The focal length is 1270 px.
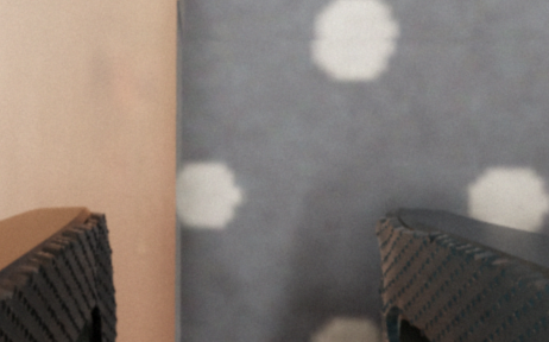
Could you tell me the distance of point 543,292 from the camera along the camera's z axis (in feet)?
0.25

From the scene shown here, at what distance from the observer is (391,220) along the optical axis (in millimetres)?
120

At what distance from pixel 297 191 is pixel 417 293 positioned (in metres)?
0.05

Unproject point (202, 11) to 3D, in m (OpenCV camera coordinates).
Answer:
(-0.009, -0.019, 0.153)

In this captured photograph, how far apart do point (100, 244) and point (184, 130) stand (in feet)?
0.13

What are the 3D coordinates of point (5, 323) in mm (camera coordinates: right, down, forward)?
(-15, 8, 70)

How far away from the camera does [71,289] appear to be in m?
0.10

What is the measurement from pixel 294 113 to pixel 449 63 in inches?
0.75

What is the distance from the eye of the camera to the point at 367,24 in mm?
150

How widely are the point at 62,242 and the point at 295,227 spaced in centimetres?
6.2

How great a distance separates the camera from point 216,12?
0.15 metres

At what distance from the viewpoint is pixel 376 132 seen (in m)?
0.15

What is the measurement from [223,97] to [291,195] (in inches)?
0.56

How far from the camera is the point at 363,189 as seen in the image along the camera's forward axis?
0.496ft

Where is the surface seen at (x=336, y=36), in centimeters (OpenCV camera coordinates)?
(0.7, -1.6, 15.1)

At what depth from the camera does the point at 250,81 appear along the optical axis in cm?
15.3

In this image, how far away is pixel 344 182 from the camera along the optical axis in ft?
0.50

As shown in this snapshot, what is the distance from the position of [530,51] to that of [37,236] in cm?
7.3
